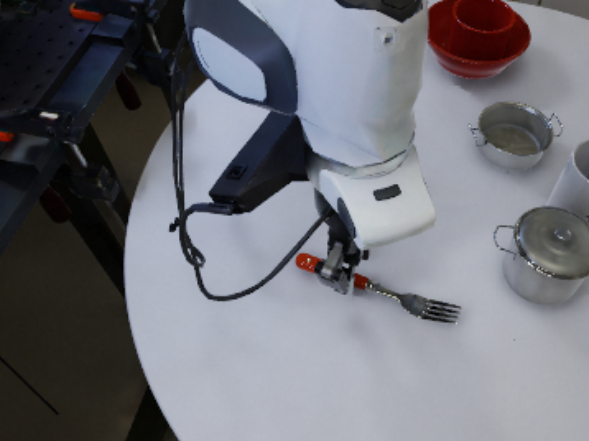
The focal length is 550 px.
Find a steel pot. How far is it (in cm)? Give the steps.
Position in the image: (515, 270)
Edges: (493, 241), (566, 299)
Span in the image = √((566 - 493)² + (299 - 241)²) = 93 px
Real span ≈ 10.5 cm
Depth = focal length · real span / span in the image = 550 · 10.5 / 93 = 62.1 cm
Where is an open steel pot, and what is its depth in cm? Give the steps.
Position in the image: (528, 130)
Edges: (489, 105), (541, 156)
Span in the image = √((541 - 489)² + (156 - 105)²) = 73 px
Real span ≈ 10.1 cm
Depth = focal length · real span / span in the image = 550 · 10.1 / 73 = 76.1 cm
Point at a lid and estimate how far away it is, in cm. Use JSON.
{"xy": [548, 249], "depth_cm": 57.6}
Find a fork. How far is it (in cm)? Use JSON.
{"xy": [412, 306], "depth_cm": 61.2}
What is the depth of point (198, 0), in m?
0.368
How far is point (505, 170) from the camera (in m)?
0.740
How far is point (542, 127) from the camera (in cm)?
75.3
